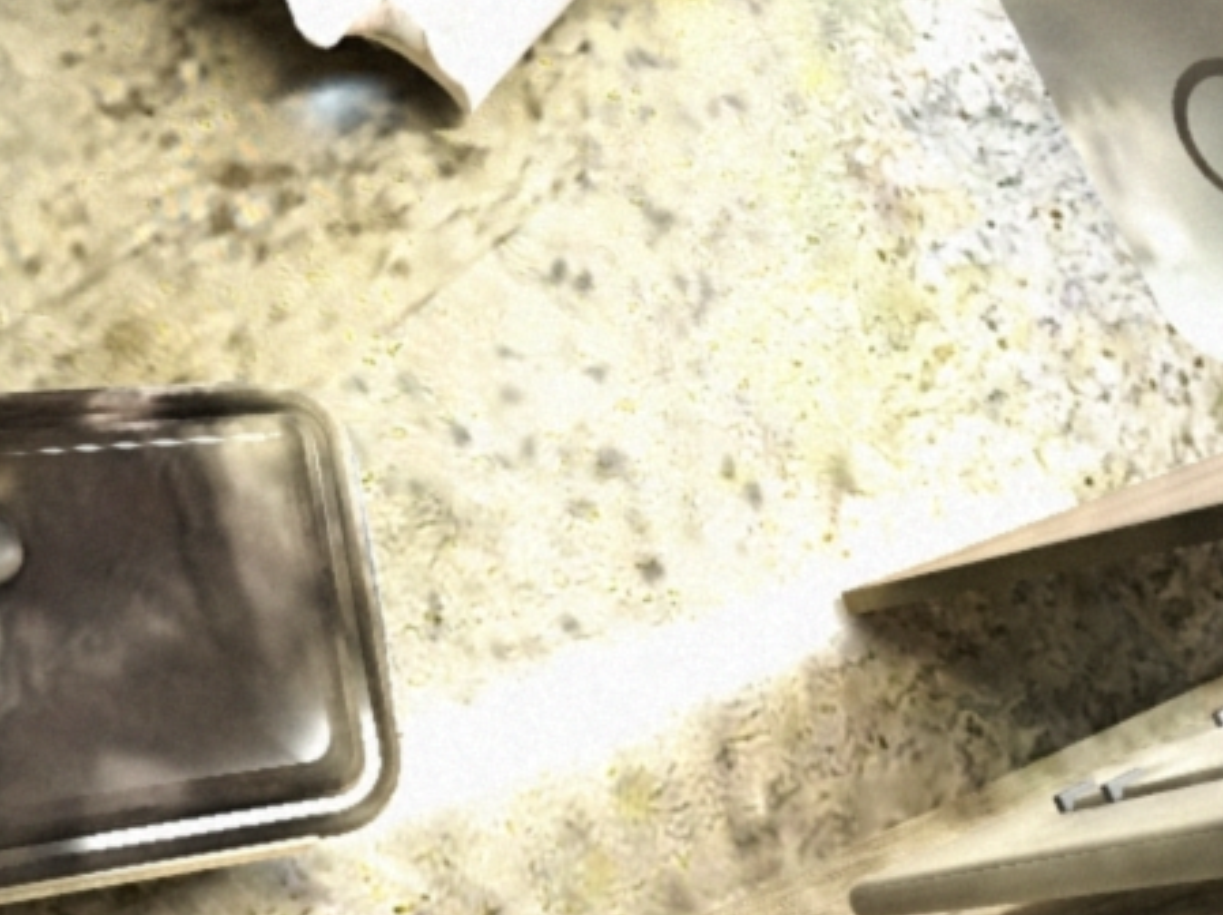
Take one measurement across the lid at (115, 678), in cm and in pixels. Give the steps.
Physical size ~ 12.0 cm
Endpoints: (95, 387), (129, 881)
Size in the image = sqrt((129 - 95)**2 + (881 - 387)**2) = 495 px
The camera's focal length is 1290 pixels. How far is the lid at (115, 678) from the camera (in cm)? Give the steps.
Depth = focal length * physical size / size in the image = 1290 * 12.0 / 495 = 31.3 cm
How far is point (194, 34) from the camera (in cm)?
43.6
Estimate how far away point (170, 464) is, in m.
0.317
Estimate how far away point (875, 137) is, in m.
0.511
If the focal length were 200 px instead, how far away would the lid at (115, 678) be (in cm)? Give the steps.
Depth = focal length * physical size / size in the image = 200 * 12.0 / 495 = 4.8 cm
